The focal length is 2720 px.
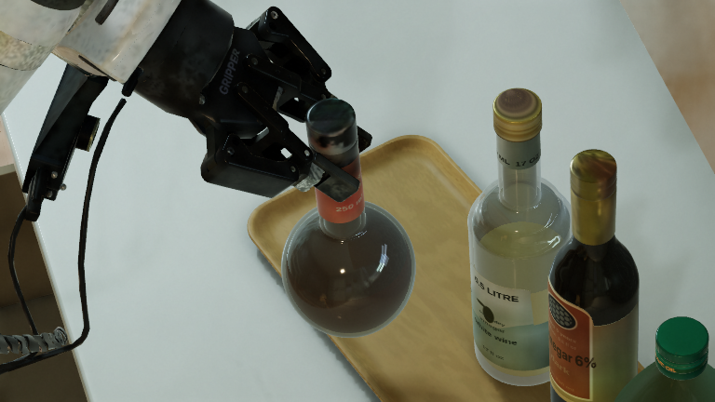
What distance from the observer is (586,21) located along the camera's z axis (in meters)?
2.117

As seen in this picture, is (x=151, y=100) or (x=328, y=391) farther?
(x=328, y=391)

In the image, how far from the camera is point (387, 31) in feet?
6.972

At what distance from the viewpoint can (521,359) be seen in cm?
184.7

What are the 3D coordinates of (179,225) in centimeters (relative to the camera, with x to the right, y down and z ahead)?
(-13.1, 1.8, 200.2)

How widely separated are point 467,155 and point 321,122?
0.325m

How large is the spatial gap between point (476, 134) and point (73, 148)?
429 millimetres

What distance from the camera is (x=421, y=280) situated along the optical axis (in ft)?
6.375

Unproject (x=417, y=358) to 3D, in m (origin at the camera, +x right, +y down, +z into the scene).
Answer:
(0.042, 0.110, 1.895)

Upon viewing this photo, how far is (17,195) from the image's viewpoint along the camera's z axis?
2.195 metres

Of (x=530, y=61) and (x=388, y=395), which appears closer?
(x=388, y=395)

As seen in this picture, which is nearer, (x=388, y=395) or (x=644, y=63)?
(x=388, y=395)

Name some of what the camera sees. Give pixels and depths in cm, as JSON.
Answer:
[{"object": "dark vinegar bottle", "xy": [596, 296], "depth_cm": 173.0}, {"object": "round dark bottle", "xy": [347, 281], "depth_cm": 179.5}]

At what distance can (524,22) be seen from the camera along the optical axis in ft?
6.960

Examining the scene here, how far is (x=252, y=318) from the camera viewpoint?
6.355 feet

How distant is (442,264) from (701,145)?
21.38 inches

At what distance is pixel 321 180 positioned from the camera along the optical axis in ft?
5.733

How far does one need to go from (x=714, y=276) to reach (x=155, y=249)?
1.331 ft
